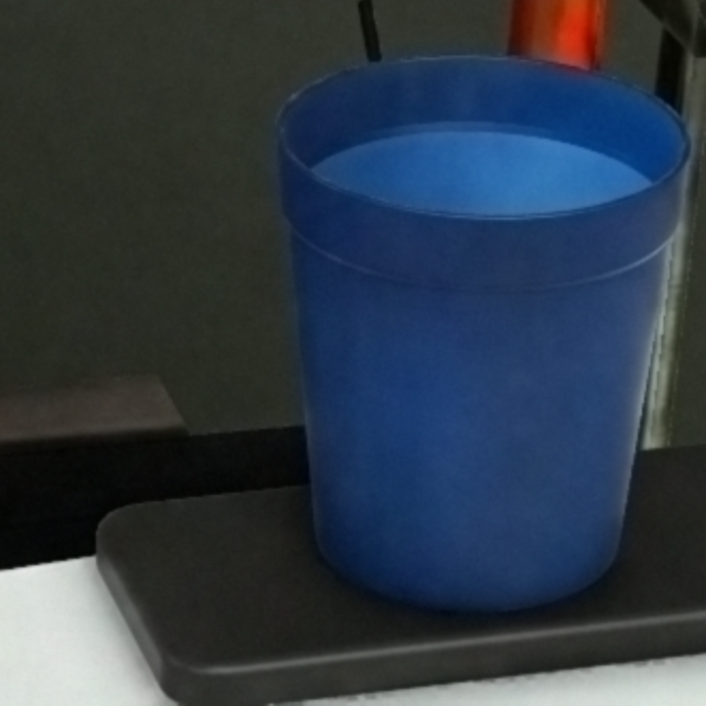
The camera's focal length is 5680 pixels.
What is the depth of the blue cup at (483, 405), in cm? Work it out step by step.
Physical size: about 10.7 cm
Edges: (483, 53), (483, 611)
Apparent size = 611 - 53 = 558 px
Distance from the camera = focal length * physical size / apparent size = 5680 * 10.7 / 558 = 108.9 cm
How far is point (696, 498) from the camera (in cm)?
108.9
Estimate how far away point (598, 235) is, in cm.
100.9
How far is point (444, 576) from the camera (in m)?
1.039
